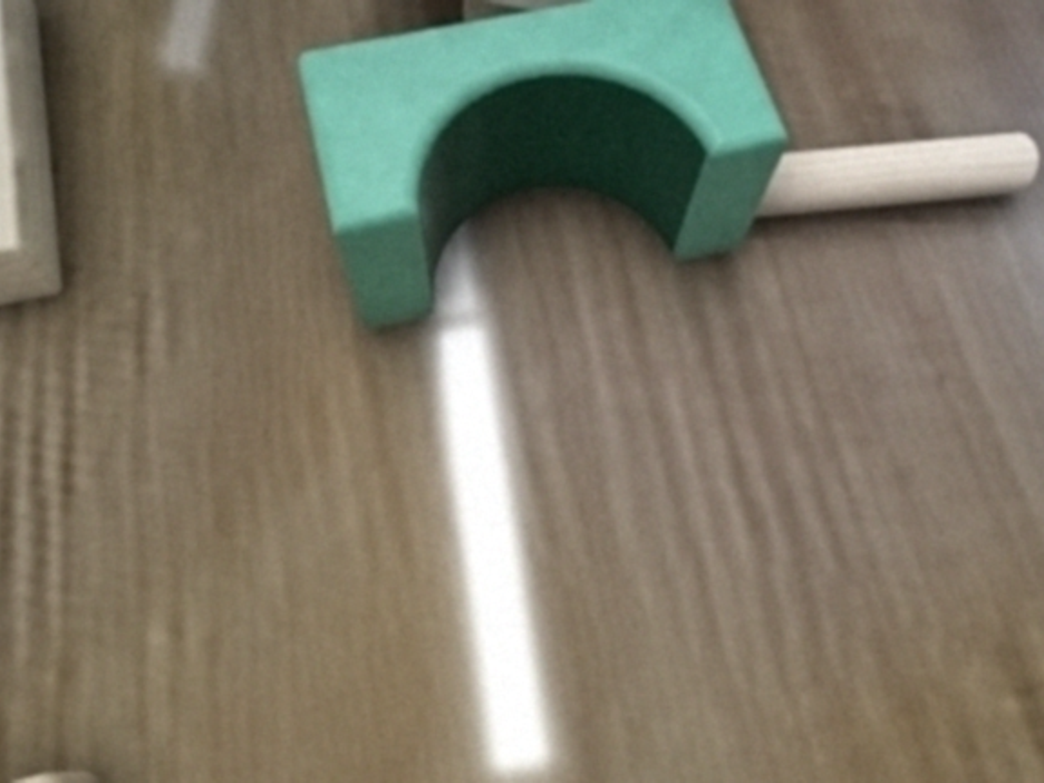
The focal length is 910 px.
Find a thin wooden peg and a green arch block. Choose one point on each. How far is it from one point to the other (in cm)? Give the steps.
Thin wooden peg: at (818, 180), depth ~ 13.8 cm
Green arch block: at (618, 67), depth ~ 11.9 cm
Gap across the image ~ 3.4 cm
Depth gap = 13.8 - 11.9 = 1.9 cm
Total distance = sqrt(gap across the image**2 + depth gap**2) = sqrt(3.4**2 + 1.9**2) = 3.9 cm
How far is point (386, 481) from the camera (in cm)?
12.7
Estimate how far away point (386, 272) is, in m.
0.121
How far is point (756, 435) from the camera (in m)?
0.131
